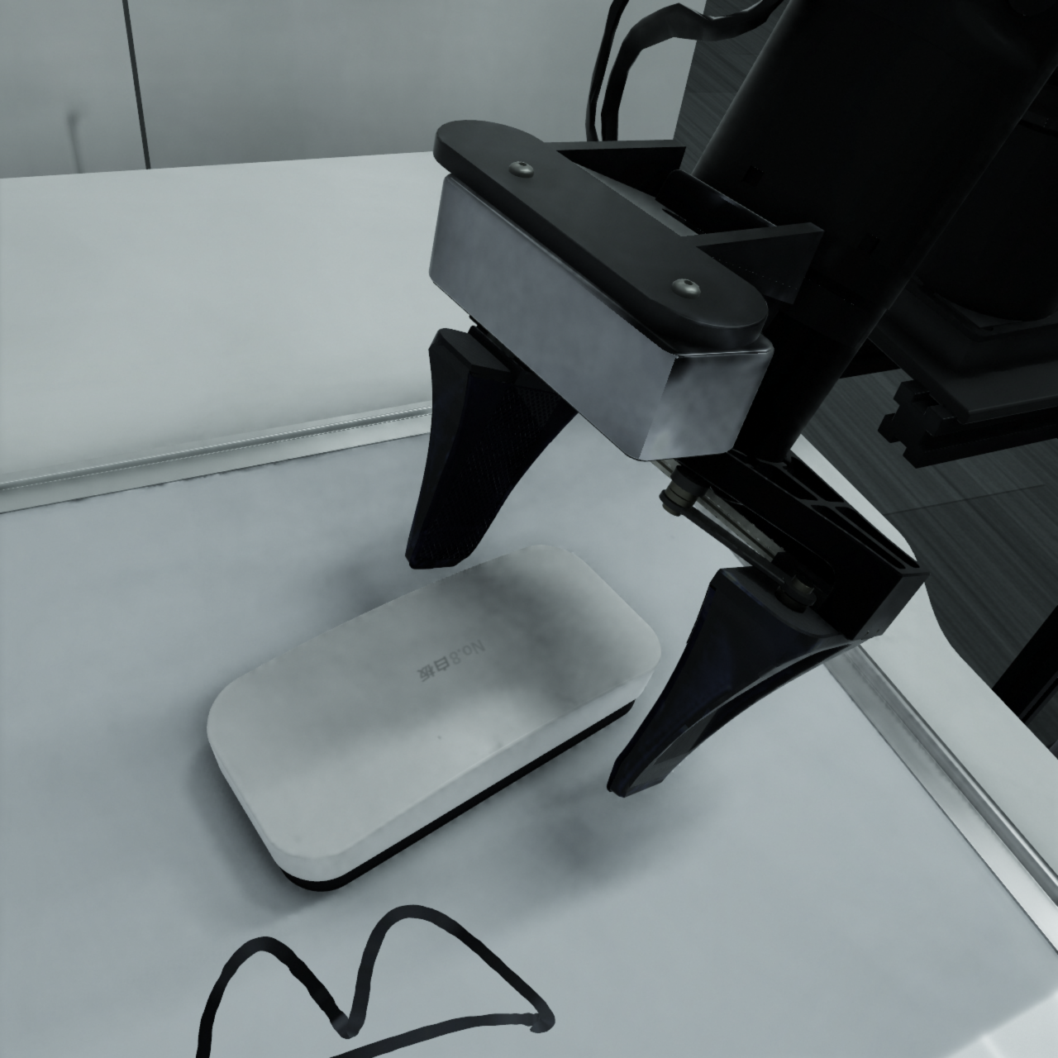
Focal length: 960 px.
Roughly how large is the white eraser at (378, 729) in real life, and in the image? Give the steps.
Real size ≈ 12.7 cm
Edge pixels: (244, 810), (612, 589)
Apparent size = √((612 − 244)² + (810 − 589)²) = 429 px
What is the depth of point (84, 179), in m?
0.528
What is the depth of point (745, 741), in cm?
30.1
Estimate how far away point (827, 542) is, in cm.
21.1
